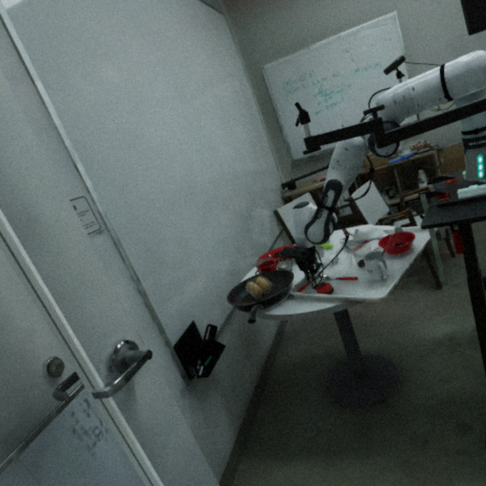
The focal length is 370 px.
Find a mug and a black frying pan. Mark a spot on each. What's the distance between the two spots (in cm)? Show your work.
Mug: pixel (376, 275), depth ≈ 144.8 cm
Black frying pan: pixel (275, 297), depth ≈ 152.6 cm
Difference in the image plane ≈ 40.7 cm
Depth difference = 152.6 - 144.8 = 7.8 cm
Straight-line distance = sqrt(difference in the image plane^2 + depth difference^2) = sqrt(40.7^2 + 7.8^2) = 41.4 cm
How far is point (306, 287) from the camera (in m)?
1.615
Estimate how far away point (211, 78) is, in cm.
256.5
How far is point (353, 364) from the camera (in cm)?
198.3
